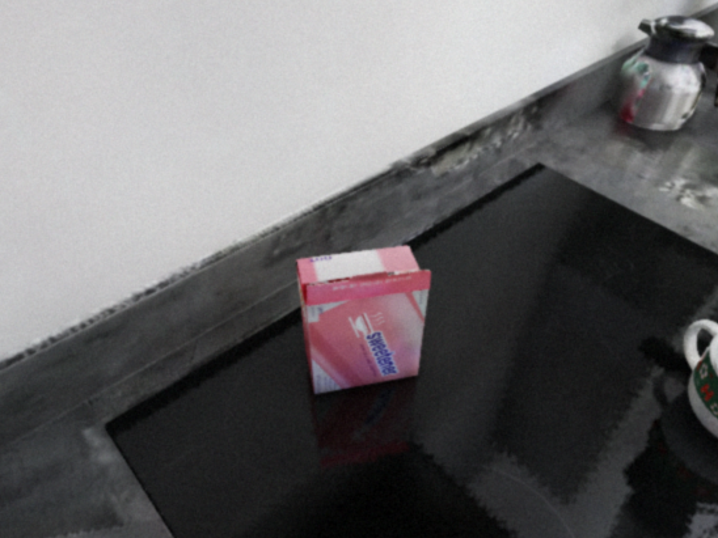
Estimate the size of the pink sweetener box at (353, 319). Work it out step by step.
True size ≈ 12.6 cm
Opposite edges: (302, 326), (425, 311)
Size in the image = √((425 − 302)² + (326 − 311)²) = 124 px
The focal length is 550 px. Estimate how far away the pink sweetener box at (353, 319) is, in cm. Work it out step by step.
Depth = focal length × true size ÷ size in the image = 550 × 12.6 ÷ 124 = 55.9 cm
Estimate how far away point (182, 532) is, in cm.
50.8
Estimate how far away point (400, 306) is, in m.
0.55
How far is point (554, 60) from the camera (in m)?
0.99
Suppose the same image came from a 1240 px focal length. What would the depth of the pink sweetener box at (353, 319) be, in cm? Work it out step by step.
Depth = focal length × true size ÷ size in the image = 1240 × 12.6 ÷ 124 = 126.0 cm
